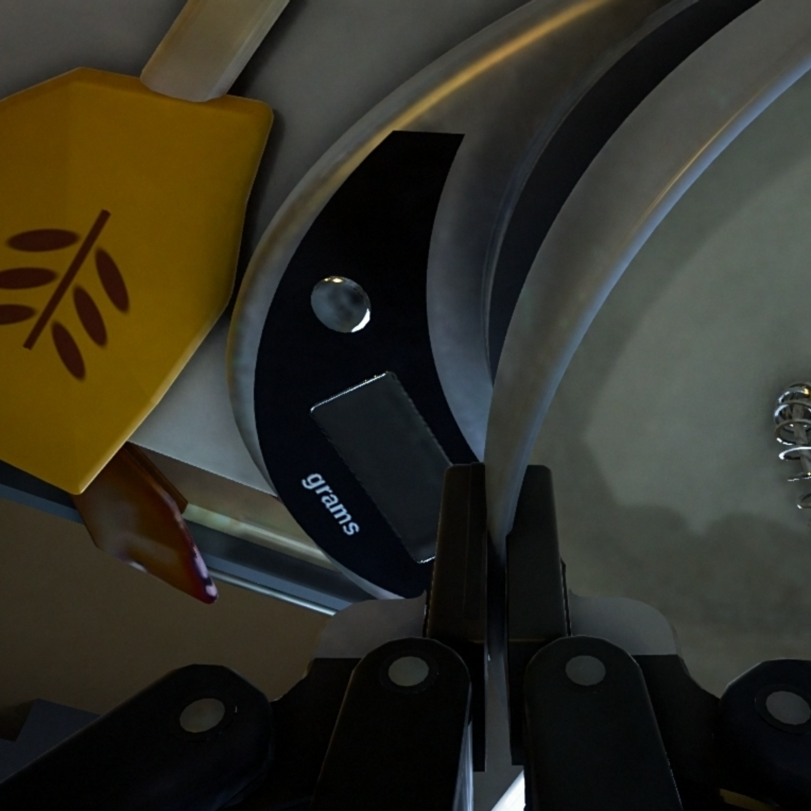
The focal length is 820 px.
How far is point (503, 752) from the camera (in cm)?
118.9
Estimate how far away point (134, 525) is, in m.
0.804
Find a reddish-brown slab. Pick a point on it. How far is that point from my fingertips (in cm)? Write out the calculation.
Where the fingertips would meet: pixel (499, 514), depth ~ 12.5 cm
Reddish-brown slab: pixel (161, 540), depth ~ 81.2 cm
Ahead = object depth - fingertip depth = 81.2 - 12.5 = 68.7 cm
Right of the fingertips ~ -33.7 cm
Down from the fingertips ~ 11.5 cm
Distance = sqrt(ahead**2 + right**2 + down**2) = sqrt(68.7**2 + (-33.7)**2 + 11.5**2) = 77.4 cm
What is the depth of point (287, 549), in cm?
91.0
